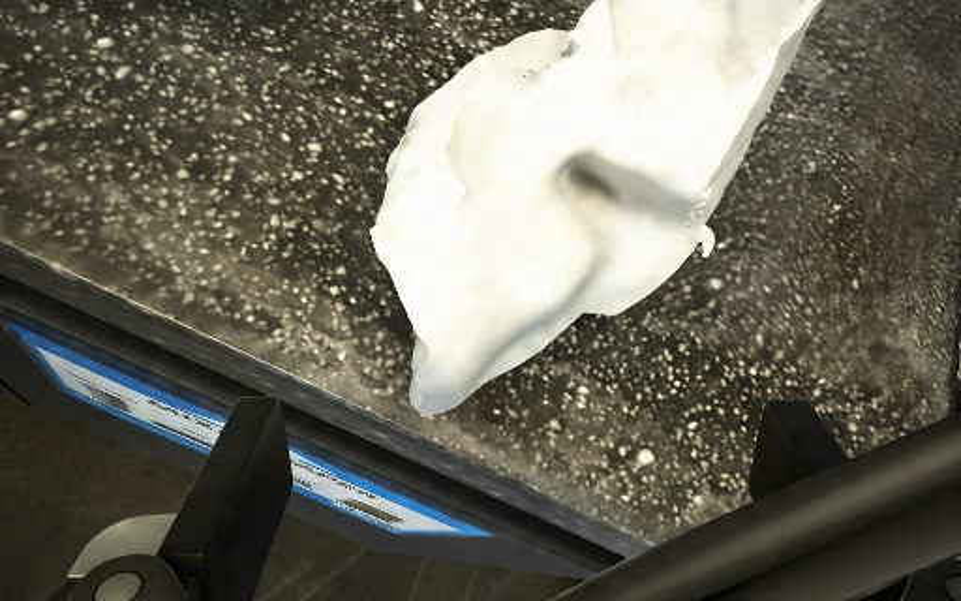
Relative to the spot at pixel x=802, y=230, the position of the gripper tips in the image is lower.
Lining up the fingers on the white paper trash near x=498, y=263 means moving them 0.1 in to the left and 0.6 in up.
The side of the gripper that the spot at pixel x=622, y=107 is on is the right.
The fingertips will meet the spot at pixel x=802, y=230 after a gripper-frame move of 4.9 in to the right, 1.0 in down and 6.1 in forward.
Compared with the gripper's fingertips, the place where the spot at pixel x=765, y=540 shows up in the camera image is lower.
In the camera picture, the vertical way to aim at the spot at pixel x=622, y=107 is up.
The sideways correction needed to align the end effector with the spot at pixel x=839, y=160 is 5.9 in to the right.
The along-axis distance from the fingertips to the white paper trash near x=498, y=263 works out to 1.2 in.
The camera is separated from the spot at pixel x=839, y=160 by 12.2 in.
